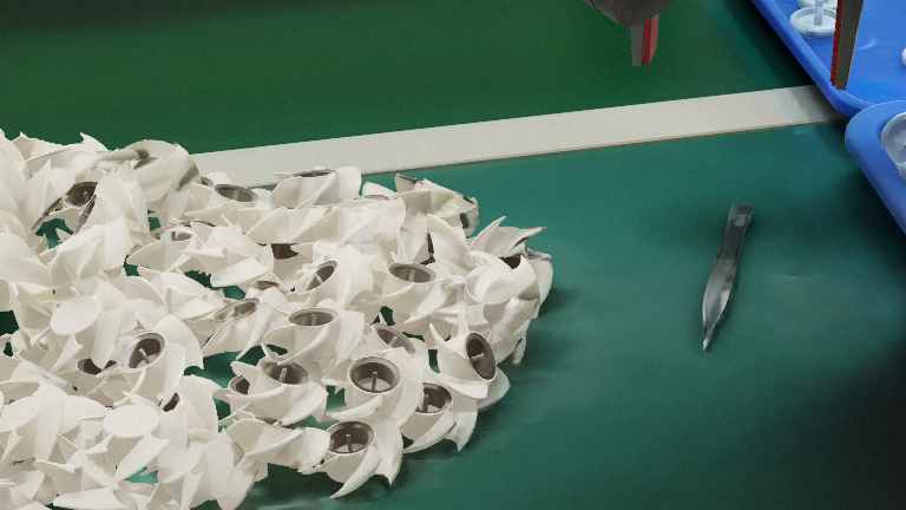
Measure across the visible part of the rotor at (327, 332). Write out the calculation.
Actual size ≈ 4.1 cm
Edge pixels: (269, 331), (363, 333)
Apparent size = √((363 − 269)² + (333 − 331)²) = 94 px
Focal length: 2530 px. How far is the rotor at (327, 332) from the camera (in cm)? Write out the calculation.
Depth = focal length × actual size / apparent size = 2530 × 4.1 / 94 = 110.4 cm
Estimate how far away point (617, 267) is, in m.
1.247
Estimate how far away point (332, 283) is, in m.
1.148
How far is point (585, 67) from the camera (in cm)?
142.8
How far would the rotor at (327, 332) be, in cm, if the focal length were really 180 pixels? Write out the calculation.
Depth = focal length × actual size / apparent size = 180 × 4.1 / 94 = 7.9 cm
